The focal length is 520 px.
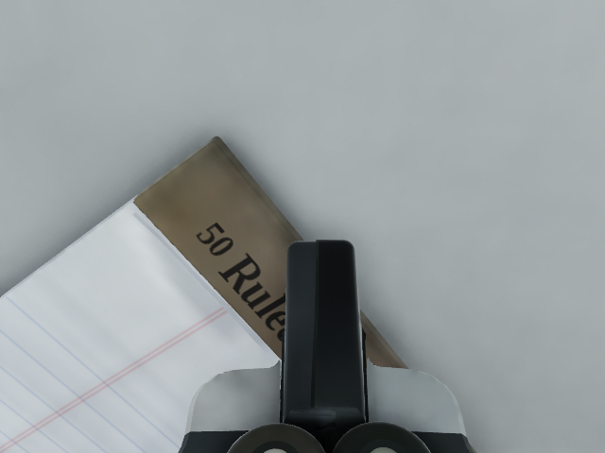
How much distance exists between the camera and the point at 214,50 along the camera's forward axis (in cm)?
10.1

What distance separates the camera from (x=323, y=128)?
0.11 metres

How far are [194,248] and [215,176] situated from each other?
1.8 cm

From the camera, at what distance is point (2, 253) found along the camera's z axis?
0.399 ft

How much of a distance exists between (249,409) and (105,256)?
6.2 cm

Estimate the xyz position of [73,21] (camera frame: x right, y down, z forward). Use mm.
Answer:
(-44, -39, 99)

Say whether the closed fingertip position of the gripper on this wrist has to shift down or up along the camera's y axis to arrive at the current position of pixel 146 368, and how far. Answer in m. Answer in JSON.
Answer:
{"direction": "down", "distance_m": 0.025}

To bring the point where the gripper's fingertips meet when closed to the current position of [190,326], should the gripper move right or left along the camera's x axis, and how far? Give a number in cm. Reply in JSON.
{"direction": "left", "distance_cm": 3.0}

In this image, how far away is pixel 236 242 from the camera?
4.41 inches

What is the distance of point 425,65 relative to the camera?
10.1 centimetres

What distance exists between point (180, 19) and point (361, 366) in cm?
7.2

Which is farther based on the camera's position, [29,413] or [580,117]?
[29,413]

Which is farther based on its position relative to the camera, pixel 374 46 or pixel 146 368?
pixel 146 368

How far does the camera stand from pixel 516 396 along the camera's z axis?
0.14 m

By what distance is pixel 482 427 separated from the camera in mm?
143

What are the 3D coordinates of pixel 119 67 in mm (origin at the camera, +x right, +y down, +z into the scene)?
(-36, -32, 103)

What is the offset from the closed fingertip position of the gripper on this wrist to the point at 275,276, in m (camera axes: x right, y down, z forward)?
(-0.009, 0.001, 0.016)

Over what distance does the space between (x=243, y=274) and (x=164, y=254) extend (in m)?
0.02

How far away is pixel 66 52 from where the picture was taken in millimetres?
101

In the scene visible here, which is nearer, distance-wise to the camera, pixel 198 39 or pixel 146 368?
pixel 198 39

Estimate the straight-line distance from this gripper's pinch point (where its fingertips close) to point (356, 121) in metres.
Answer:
0.03

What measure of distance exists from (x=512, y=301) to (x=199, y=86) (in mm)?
88

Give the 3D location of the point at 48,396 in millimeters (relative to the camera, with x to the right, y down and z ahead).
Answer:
(-65, 44, 132)

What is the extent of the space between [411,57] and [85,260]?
81mm

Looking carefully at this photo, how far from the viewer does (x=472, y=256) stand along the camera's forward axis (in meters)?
0.12
